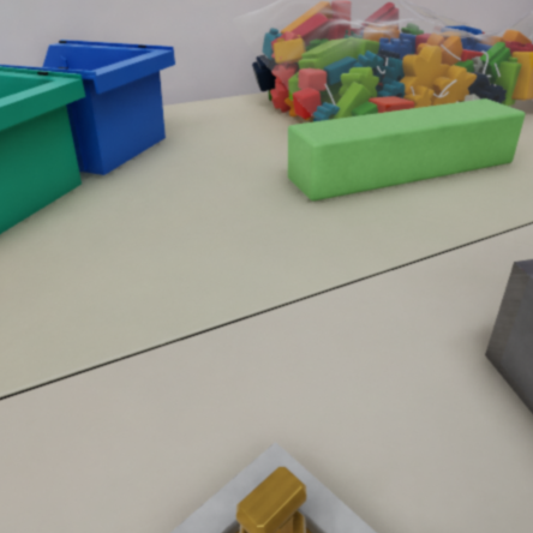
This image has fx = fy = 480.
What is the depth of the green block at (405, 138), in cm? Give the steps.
Physical size ≈ 5.8 cm
Edges: (402, 110), (411, 182)
Size in pixels = √((411 − 402)² + (182 − 110)²) = 73 px
Depth = focal length × physical size / size in pixels = 480 × 5.8 / 73 = 38.1 cm
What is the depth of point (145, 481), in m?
0.162
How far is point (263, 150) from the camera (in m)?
0.424
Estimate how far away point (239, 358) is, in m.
0.210
